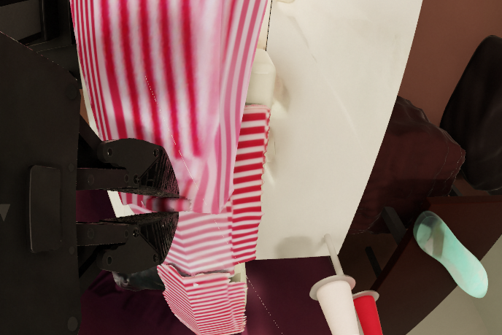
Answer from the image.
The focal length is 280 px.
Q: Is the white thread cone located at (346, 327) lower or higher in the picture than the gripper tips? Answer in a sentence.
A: In the picture, the white thread cone located at (346, 327) appears lower than the gripper tips.
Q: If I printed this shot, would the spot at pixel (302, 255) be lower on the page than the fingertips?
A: Yes.
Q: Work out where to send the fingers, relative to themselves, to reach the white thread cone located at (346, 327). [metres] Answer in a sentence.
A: Expressed in the hand's own frame, the displacement to the white thread cone located at (346, 327) is 0.174 metres to the right, 0.217 metres down and 0.260 metres forward.
